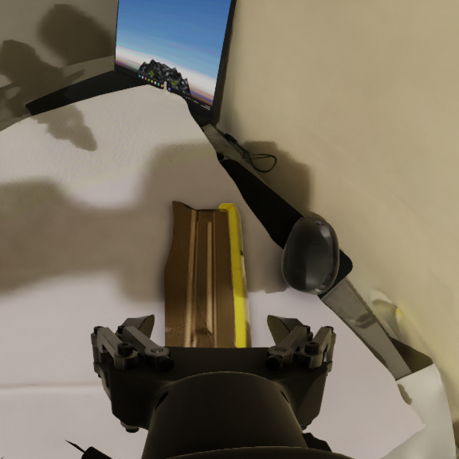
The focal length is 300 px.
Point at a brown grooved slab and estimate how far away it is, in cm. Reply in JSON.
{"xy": [214, 311], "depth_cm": 25.6}
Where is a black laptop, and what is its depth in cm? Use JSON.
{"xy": [185, 27], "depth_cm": 42.7}
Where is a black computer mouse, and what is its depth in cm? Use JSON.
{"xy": [314, 245], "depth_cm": 27.4}
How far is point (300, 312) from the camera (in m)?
0.262
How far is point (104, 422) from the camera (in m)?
0.193
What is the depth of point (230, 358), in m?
0.123
